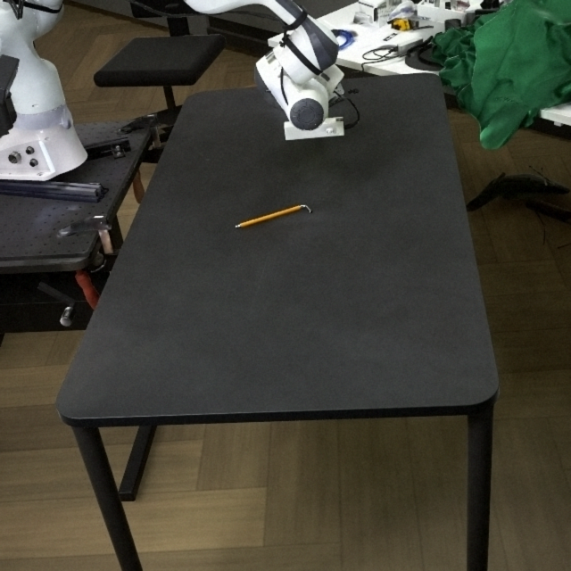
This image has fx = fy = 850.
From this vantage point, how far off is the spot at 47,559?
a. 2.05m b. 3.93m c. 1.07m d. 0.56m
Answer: a. 2.05m
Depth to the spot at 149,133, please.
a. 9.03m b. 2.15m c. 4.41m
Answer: b. 2.15m
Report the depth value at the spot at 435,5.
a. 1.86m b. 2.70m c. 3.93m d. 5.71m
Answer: b. 2.70m
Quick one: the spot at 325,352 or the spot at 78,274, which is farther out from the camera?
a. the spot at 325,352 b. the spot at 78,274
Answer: b. the spot at 78,274
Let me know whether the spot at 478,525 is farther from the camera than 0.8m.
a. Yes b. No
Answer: a. Yes
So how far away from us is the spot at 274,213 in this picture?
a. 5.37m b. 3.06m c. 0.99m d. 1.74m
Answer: d. 1.74m
